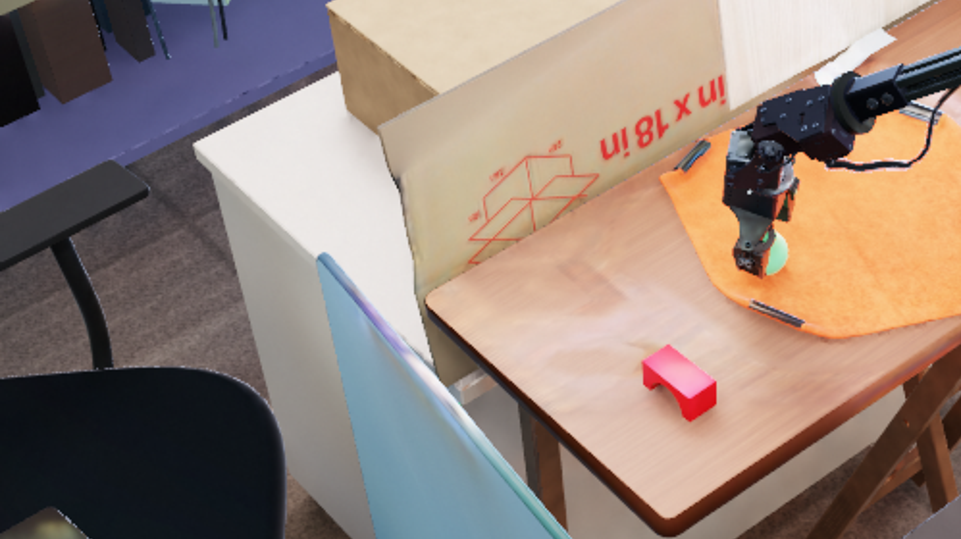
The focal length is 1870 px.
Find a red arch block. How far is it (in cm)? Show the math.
Pixel: (690, 380)
Edges: (647, 356), (710, 408)
Apparent size = √((710 - 647)² + (408 - 356)²) = 82 px
True size ≈ 6.7 cm
Distance = focal length × true size / apparent size = 1870 × 6.7 / 82 = 152.8 cm
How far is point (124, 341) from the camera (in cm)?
260.2
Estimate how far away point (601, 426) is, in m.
1.511
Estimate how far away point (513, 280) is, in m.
1.636
